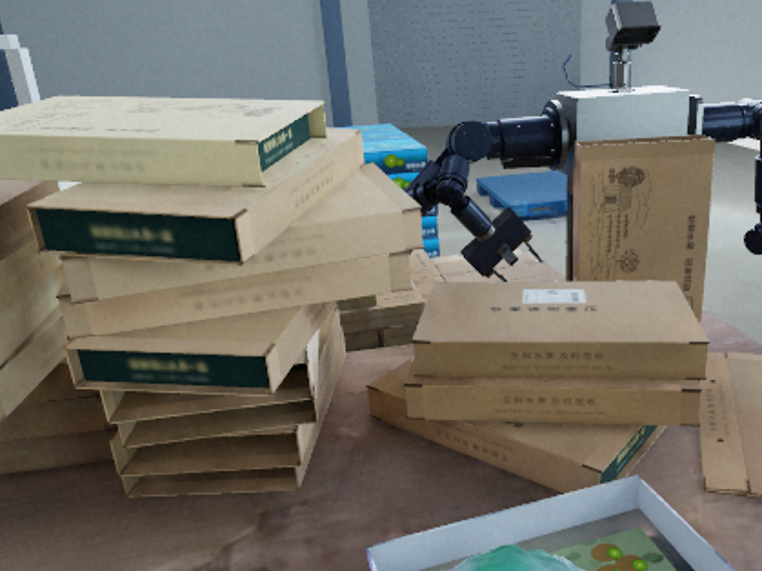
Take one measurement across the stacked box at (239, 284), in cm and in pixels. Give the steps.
Physical size: about 52.7 cm
Endpoints: (61, 310), (408, 260)
Size in pixels = sqrt((408 - 61)^2 + (310 - 260)^2) = 351 px
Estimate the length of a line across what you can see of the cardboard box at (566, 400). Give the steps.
Physical size: about 52.7 cm
Endpoints: (405, 389), (698, 409)
Size in pixels = sqrt((698 - 405)^2 + (409 - 389)^2) = 294 px
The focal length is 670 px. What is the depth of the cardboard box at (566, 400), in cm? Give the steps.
Distance = focal length * physical size / size in pixels = 670 * 52.7 / 294 = 120.1 cm
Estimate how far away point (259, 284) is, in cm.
107.0
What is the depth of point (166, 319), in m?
1.043
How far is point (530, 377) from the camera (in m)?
1.243
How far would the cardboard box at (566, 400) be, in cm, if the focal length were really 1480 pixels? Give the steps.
Distance = focal length * physical size / size in pixels = 1480 * 52.7 / 294 = 265.3 cm
